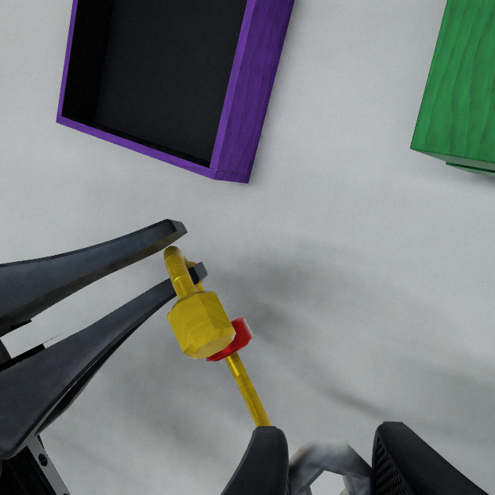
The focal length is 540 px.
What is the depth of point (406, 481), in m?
0.085
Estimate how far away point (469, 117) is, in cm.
12.6
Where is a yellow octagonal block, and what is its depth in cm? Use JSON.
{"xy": [193, 324], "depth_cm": 12.5}
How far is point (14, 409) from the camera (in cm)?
14.5
